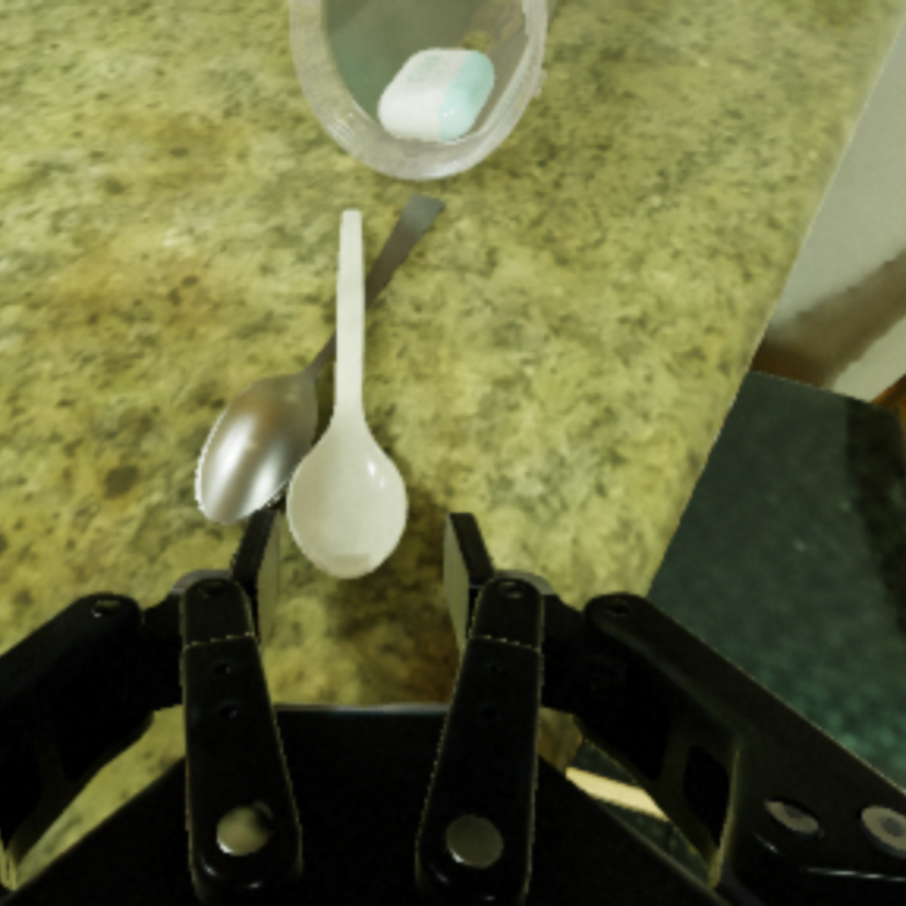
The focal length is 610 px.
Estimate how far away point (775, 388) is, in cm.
65.1
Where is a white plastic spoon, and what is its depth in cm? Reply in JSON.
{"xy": [350, 486], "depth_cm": 19.7}
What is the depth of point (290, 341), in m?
0.231
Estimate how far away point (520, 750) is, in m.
0.076
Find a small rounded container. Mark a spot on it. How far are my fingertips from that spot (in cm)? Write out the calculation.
Where the fingertips would meet: pixel (362, 540), depth ≈ 16.7 cm
Small rounded container: pixel (454, 92), depth ≈ 26.5 cm
Ahead = object depth − fingertip depth = 26.5 − 16.7 = 9.8 cm
Right of the fingertips ≈ 3.9 cm
Down from the fingertips ≈ -18.0 cm
Straight-line distance = √(ahead² + right² + down²) = √(9.8² + 3.9² + (-18.0)²) = 20.9 cm
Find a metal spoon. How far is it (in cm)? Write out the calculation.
Location: (265, 429)
Edges: (232, 402), (311, 448)
Span in pixels = √((311 − 232)² + (448 − 402)²) = 91 px
Real span ≈ 3.0 cm
Distance = focal length × real span ÷ span in pixels = 610 × 3.0 ÷ 91 = 20.1 cm
